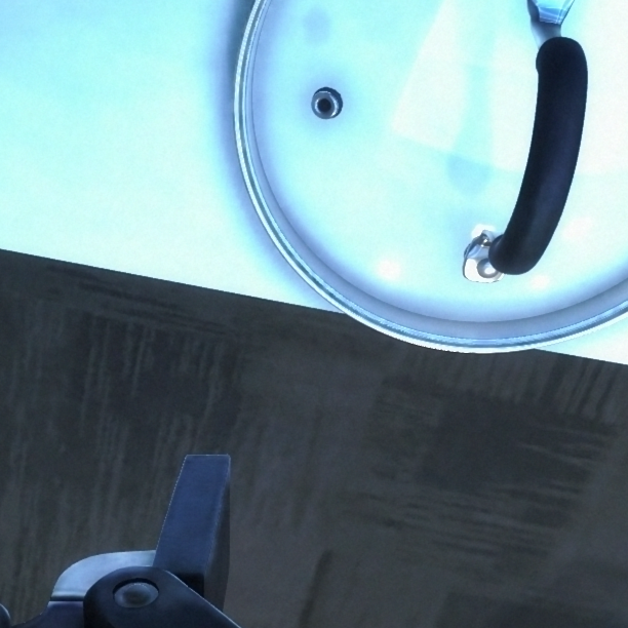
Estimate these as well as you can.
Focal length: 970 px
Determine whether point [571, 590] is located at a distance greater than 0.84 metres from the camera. Yes
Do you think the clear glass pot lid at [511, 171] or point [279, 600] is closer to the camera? The clear glass pot lid at [511, 171]
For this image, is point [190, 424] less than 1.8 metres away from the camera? Yes
